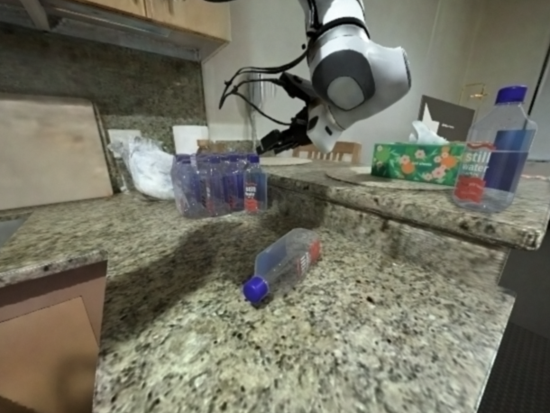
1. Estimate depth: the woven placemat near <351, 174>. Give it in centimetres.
65
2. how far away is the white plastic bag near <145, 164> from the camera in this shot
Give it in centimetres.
75
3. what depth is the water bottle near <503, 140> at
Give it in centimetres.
30
